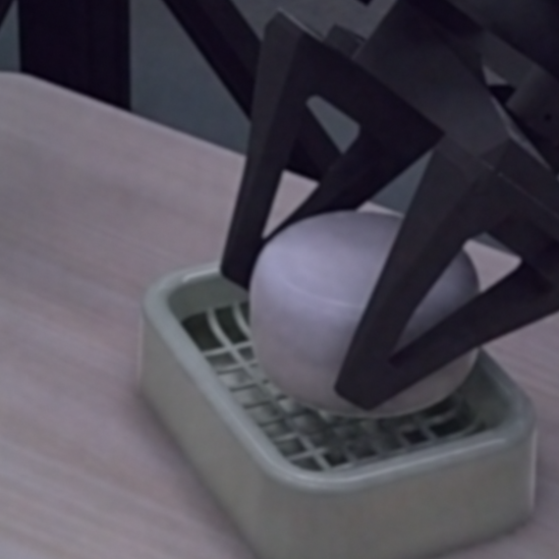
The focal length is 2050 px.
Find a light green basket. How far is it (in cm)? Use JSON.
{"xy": [333, 506], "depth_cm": 55.3}
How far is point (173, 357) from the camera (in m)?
0.61
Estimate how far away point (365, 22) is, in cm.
235.7
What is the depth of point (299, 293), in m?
0.56
